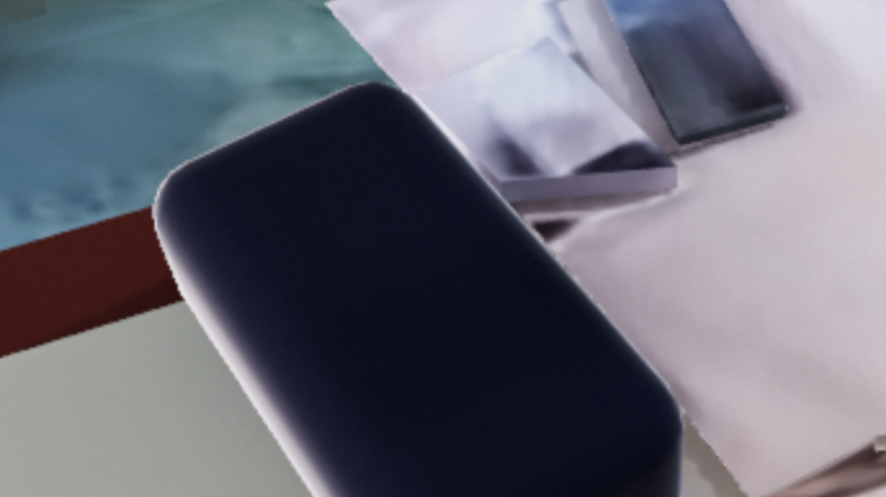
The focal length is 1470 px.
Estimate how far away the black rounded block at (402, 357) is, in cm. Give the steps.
True size ≈ 15.5 cm
Edges: (277, 440), (556, 257)
Size in the image = √((556 − 277)² + (440 − 257)²) = 334 px
Distance from the camera = focal length × true size / size in the image = 1470 × 15.5 / 334 = 68.2 cm
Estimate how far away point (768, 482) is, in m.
0.735
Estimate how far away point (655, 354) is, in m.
0.787
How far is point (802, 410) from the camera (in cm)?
76.2
